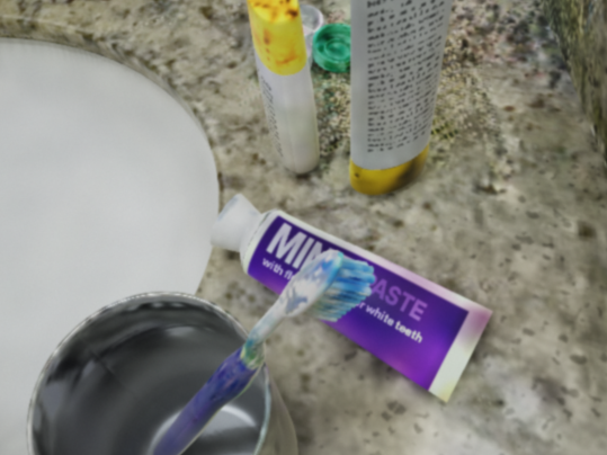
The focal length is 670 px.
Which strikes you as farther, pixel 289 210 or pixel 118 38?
pixel 118 38

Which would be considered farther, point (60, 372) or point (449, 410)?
point (449, 410)

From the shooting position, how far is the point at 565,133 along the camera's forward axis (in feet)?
1.308

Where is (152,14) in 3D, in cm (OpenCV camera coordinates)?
(-10.8, -15.3, 47.0)

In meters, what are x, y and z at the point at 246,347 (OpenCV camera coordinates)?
(-0.017, 0.036, 0.203)

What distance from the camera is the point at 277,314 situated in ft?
0.591

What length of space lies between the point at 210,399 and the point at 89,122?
35.5 centimetres

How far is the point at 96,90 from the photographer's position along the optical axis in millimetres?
511

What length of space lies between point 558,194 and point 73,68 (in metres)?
0.359

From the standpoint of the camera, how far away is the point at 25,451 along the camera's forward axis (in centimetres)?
47.6

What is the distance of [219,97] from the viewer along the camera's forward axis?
0.428 m

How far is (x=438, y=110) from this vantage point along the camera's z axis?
0.413 meters

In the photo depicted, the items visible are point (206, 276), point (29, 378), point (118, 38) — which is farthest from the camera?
point (29, 378)

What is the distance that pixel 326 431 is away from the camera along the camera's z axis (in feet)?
1.048

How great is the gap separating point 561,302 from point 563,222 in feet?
0.159

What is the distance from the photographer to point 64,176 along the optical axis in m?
0.541

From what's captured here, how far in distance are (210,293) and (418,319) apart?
0.111m
